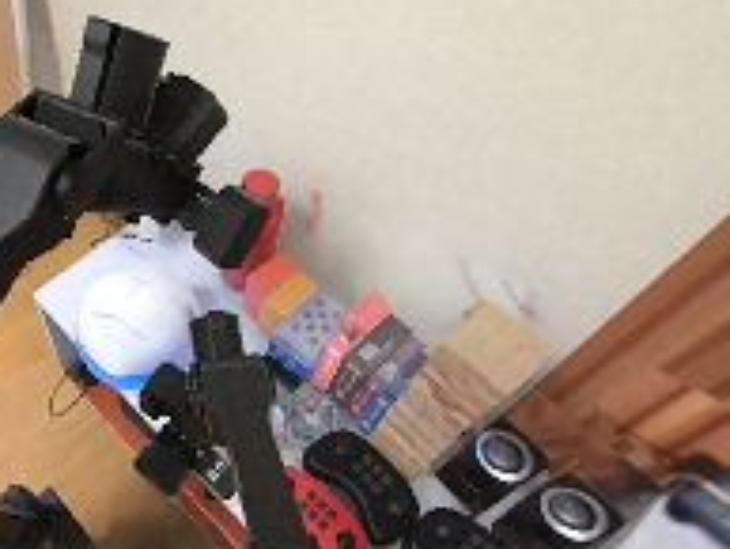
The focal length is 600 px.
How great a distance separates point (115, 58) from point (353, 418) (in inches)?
23.90

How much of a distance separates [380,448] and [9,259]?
23.75 inches

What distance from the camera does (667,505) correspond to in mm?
720

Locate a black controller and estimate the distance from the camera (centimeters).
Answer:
(342, 463), 77.6 centimeters

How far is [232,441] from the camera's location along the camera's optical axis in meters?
0.495

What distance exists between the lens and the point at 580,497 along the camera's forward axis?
736mm

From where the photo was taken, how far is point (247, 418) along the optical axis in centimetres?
51.9

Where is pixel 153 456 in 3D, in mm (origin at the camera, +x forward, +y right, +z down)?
(636, -244, 212)

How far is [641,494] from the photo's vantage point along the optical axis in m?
0.738

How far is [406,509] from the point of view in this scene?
2.457 ft

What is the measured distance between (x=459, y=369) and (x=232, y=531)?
0.440 m

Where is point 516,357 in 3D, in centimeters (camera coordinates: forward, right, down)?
(65.2, 12.4, 8.7)

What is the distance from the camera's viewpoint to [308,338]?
81.3 centimetres

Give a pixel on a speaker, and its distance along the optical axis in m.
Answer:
(542,539), 0.779 m

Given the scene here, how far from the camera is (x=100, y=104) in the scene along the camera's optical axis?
0.378 m
